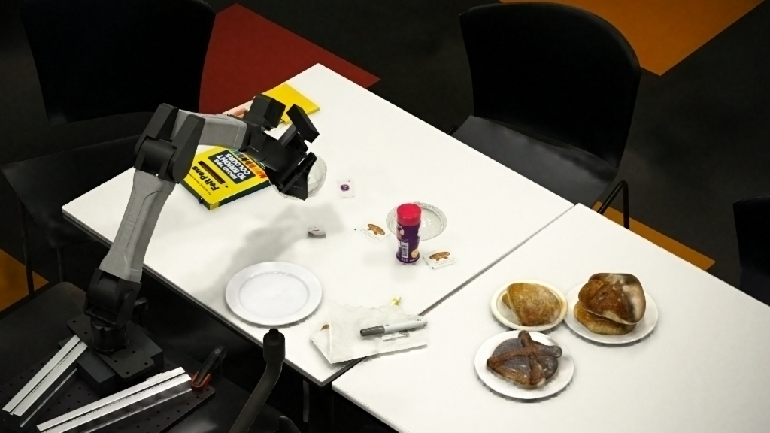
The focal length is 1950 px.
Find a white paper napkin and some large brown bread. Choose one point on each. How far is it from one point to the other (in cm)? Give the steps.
White paper napkin: pixel (349, 346), depth ≈ 367.4 cm
Large brown bread: pixel (610, 300), depth ≈ 369.4 cm
Offset across the image ≈ 50.2 cm
Depth offset = 369.4 - 367.4 = 2.0 cm
Straight-line distance = √(offset across the image² + depth offset²) = √(50.2² + 2.0²) = 50.2 cm
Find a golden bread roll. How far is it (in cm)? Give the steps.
Position in the image: (535, 298)
Edge pixels: (510, 306), (557, 299)
Apparent span = √((557 - 510)² + (306 - 299)²) = 48 px
Real span ≈ 9.2 cm
Distance from the camera = focal length × real span / apparent span = 1950 × 9.2 / 48 = 373.8 cm
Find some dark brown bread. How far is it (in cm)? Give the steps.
Position in the image: (523, 364)
Edge pixels: (497, 345), (554, 373)
Apparent span = √((554 - 497)² + (373 - 345)²) = 64 px
Real span ≈ 12.4 cm
Distance from the camera = focal length × real span / apparent span = 1950 × 12.4 / 64 = 377.8 cm
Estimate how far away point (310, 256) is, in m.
3.917
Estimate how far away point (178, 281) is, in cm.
385.0
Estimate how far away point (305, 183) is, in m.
3.908
